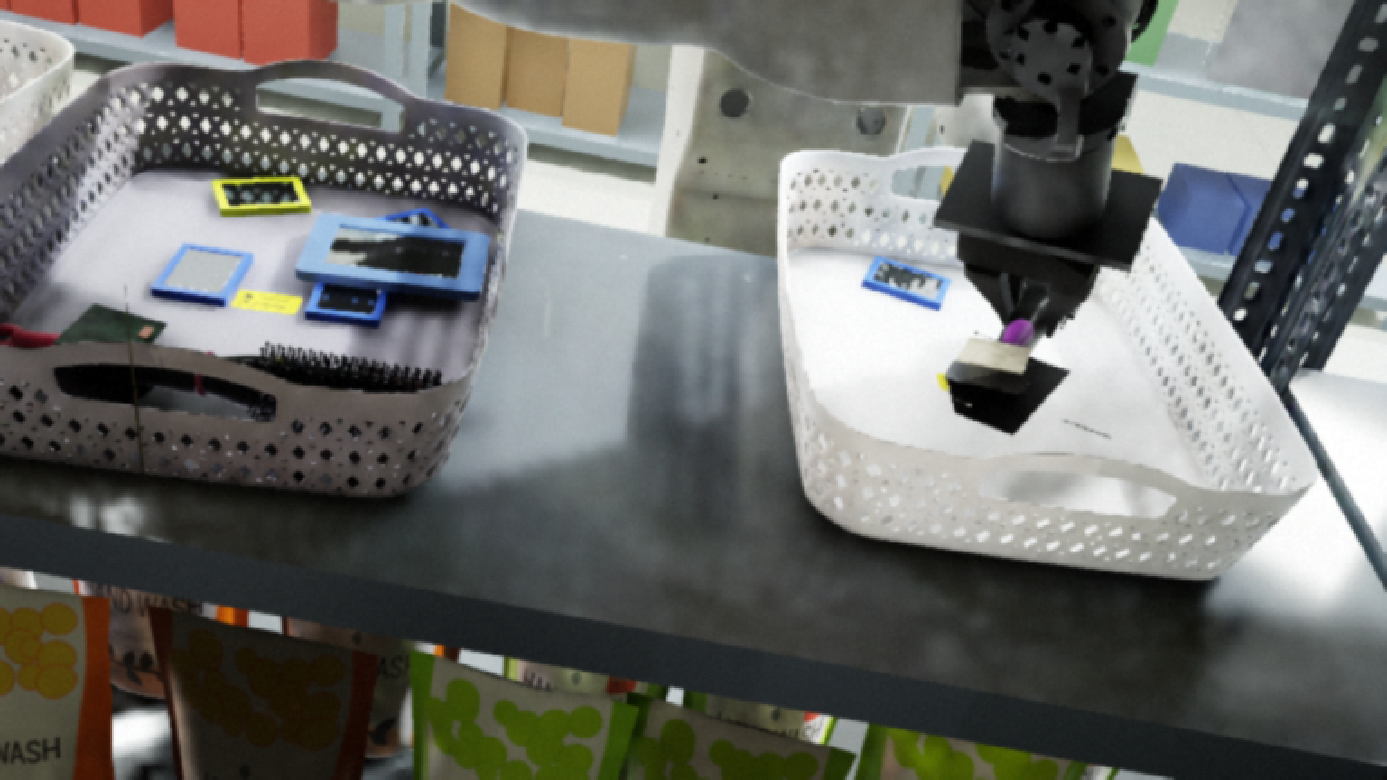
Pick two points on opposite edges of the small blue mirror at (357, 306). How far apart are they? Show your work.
Actual size: about 4.2 cm
Edges: (309, 300), (384, 310)
Apparent size = sqrt((384 - 309)^2 + (310 - 300)^2) = 76 px
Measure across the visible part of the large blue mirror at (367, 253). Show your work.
Actual size: about 10.6 cm
Edges: (303, 245), (485, 268)
Apparent size = sqrt((485 - 303)^2 + (268 - 245)^2) = 183 px
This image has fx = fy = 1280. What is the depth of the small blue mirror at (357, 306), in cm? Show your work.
Distance = focal length * actual size / apparent size = 1280 * 4.2 / 76 = 70.7 cm
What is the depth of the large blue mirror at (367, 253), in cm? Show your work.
Distance = focal length * actual size / apparent size = 1280 * 10.6 / 183 = 74.1 cm
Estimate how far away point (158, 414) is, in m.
0.562
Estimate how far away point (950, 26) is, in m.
0.567
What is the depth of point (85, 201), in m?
0.752
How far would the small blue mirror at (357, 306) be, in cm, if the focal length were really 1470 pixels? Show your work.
Distance = focal length * actual size / apparent size = 1470 * 4.2 / 76 = 81.2 cm
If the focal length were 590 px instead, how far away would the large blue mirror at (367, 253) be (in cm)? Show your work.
Distance = focal length * actual size / apparent size = 590 * 10.6 / 183 = 34.2 cm
